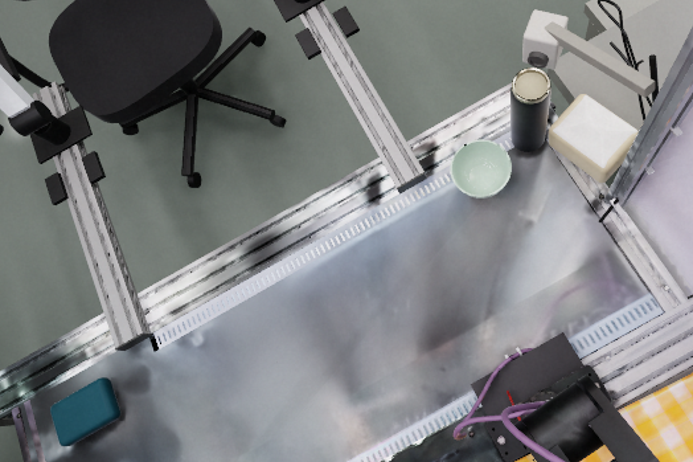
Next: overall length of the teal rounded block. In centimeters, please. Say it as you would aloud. Twelve centimetres.
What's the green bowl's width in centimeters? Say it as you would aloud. Eleven centimetres.
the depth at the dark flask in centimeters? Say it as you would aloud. Ninety-two centimetres.
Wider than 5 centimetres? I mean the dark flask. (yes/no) Yes.
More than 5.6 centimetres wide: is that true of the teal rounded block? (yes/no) Yes.
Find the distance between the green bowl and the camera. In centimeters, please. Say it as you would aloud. One hundred eight centimetres.
